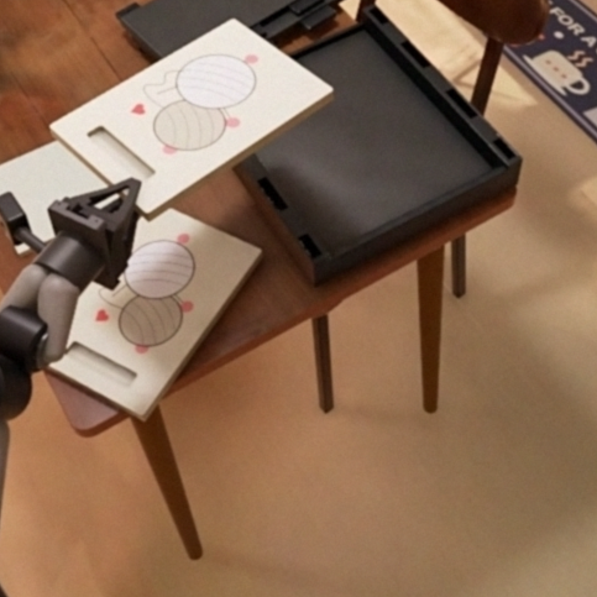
- Estimate the distance from the camera to the black tray at (366, 177). Use metres.
- About 1.32 meters
- How far does the spot at (124, 204) lie from the point of view of this shot (metres)?
- About 0.98 meters
- How far apart, point to point, are the black tray at (366, 177) and the spot at (331, 62) (metres)?
- About 0.23 meters
